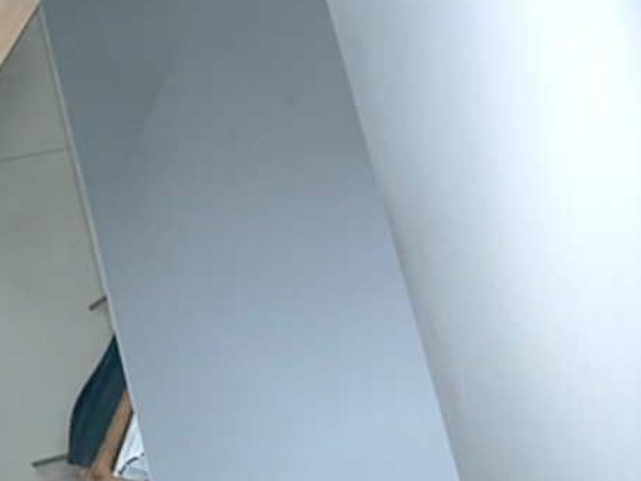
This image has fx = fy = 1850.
Q1. Measure how far the point at (193, 12) and the point at (49, 367) are from each other. Use feet. Roughly is fine.
A1. ~8 ft

Q2. What's the camera's distance to the point at (4, 309) in feet? Roughly is fine.
A2. ~14 ft

Q3. Is the point at (193, 12) further back in the scene than the point at (49, 367)? Answer yes or no.
A3. no

Q4. Less than 6.1 ft from the camera: is that where the point at (438, 249) is? Answer yes or no.
A4. no

Q5. At what distance from the camera does the point at (573, 346) appear in feet? Roughly is fine.
A5. ~9 ft

Q6. Looking at this photo, what's the depth of the point at (364, 126) in feet? Roughly is fine.
A6. ~12 ft

